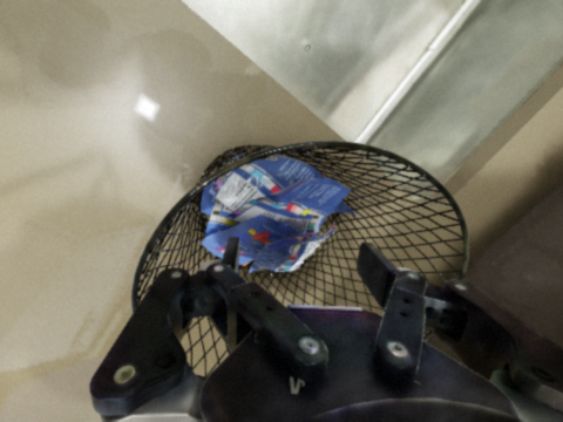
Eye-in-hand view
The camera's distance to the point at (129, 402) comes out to 5.7 cm.
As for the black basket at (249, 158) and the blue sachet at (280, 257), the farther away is the blue sachet.
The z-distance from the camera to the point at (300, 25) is 36.6 cm.
